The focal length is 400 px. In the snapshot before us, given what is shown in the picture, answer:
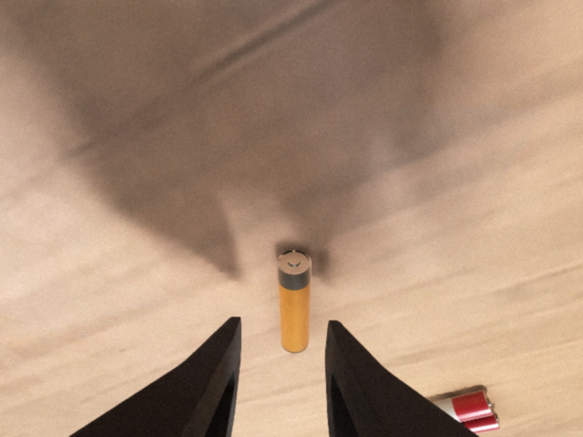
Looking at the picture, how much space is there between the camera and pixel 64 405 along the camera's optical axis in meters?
0.20

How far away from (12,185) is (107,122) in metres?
0.04

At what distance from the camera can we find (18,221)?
4.50 inches

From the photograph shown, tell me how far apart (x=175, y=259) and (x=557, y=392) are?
0.18m

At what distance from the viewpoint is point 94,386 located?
18.4cm

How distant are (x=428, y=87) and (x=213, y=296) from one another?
3.70 inches

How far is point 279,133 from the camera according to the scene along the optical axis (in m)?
0.09

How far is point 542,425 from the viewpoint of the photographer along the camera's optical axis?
0.21 meters

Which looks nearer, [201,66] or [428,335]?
[201,66]

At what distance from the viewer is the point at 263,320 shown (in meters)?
0.15

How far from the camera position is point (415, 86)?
8.6cm

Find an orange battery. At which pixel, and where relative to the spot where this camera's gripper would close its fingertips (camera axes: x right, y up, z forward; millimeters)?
(289, 279), offset (2, 17, -2)

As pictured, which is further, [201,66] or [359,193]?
[359,193]

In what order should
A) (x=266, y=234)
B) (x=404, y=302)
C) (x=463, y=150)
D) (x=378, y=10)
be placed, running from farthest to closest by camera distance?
(x=404, y=302) > (x=266, y=234) > (x=463, y=150) > (x=378, y=10)

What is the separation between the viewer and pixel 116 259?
0.12 m

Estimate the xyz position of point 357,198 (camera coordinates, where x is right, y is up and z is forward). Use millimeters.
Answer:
(18, 6, 107)

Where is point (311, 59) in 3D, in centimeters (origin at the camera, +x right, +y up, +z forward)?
(0.4, 3.3, 8.2)

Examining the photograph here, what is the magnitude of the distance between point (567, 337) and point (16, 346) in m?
0.22
